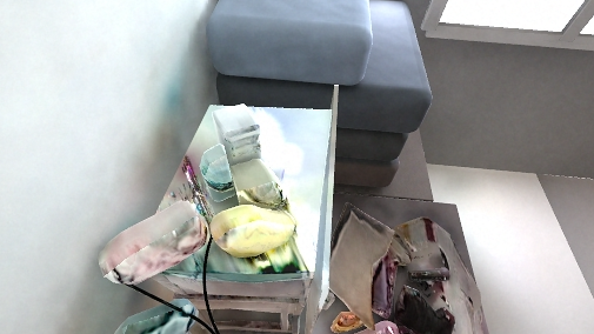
farther target (the dark cylinder at (427, 273), the black cords at (204, 275)) = The dark cylinder.
closer one (the spot at pixel (221, 165), the spot at pixel (379, 145)) = The spot at pixel (221, 165).
depth at the spot at pixel (584, 11) = 970 millimeters.
the spot at pixel (404, 74) observed depth = 750 millimeters.
farther target (the spot at pixel (468, 52), the spot at pixel (426, 320)) = The spot at pixel (468, 52).
the beige paper bag at (355, 240) distance from lens = 848 millimeters.
Distance (the beige paper bag at (355, 240), the dark cylinder at (427, 273)) = 209 millimeters.
camera range to the spot at pixel (188, 302) = 381 millimeters.
